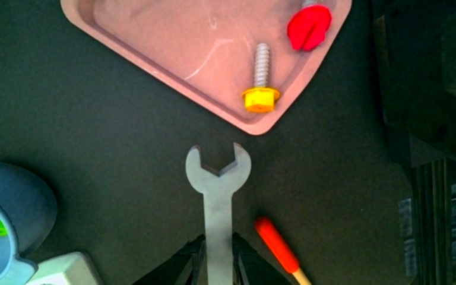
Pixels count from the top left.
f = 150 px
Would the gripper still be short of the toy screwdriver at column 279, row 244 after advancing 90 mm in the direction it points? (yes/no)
No.
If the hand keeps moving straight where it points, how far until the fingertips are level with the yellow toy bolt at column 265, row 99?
2.1 cm.
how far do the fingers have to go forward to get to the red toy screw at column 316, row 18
1.9 cm.
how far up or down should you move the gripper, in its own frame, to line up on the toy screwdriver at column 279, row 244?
4.7 cm down.
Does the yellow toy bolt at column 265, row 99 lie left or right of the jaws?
Right.
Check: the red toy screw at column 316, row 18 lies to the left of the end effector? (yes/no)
No.
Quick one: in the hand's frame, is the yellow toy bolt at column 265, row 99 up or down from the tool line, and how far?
11.3 cm up.
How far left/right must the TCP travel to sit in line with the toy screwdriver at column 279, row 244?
6.7 cm to the right.
